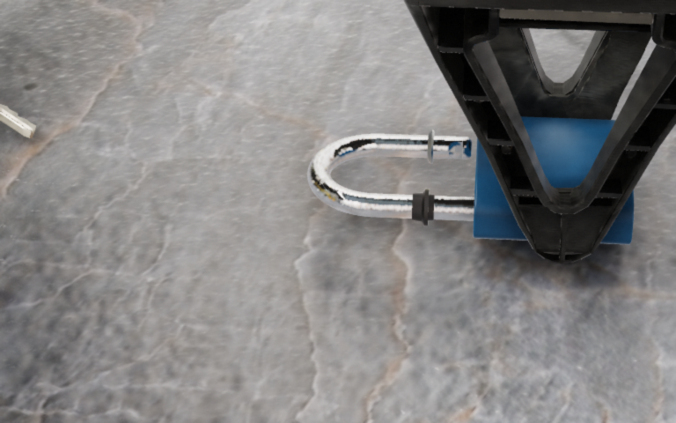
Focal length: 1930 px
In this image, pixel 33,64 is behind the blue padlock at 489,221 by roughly 85 mm.
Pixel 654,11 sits 355 mm from the camera.
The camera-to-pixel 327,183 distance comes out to 422 mm.
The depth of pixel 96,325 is 414 mm.
